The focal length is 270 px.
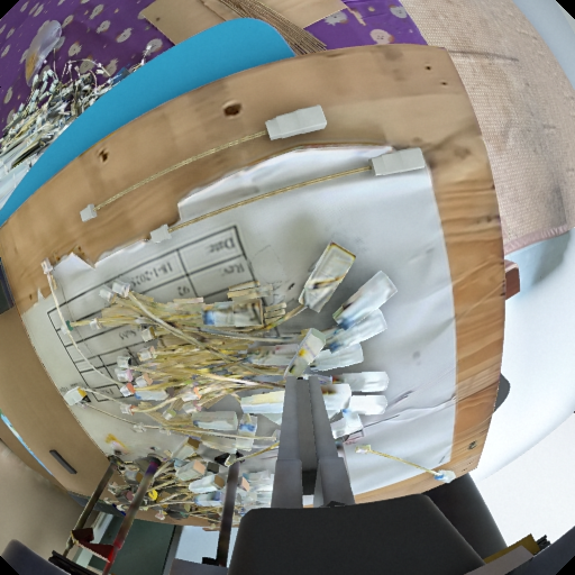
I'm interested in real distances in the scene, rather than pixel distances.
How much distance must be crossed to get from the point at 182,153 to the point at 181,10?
50.8cm

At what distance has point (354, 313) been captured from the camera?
5.39 inches

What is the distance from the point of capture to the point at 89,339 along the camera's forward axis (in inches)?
6.16

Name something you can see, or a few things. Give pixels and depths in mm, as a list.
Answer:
- small rectangular block (308,354): 132 mm

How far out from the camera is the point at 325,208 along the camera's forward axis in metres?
0.133

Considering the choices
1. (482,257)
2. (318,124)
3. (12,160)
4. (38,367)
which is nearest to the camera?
(318,124)

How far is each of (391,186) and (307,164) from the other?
46mm

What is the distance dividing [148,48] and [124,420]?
0.578 metres

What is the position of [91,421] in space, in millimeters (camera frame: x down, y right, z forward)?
(124, -181, 183)

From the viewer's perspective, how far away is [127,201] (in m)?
0.130

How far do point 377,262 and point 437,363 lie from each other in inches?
3.47

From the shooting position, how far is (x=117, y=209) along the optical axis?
131 mm

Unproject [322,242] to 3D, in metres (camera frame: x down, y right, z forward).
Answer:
(-0.024, 0.018, 0.138)

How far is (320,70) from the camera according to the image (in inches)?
4.34

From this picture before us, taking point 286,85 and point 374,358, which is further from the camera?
point 374,358

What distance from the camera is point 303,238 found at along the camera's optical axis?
0.452 feet

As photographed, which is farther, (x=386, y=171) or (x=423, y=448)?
(x=423, y=448)

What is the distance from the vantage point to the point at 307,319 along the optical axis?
15.1 centimetres
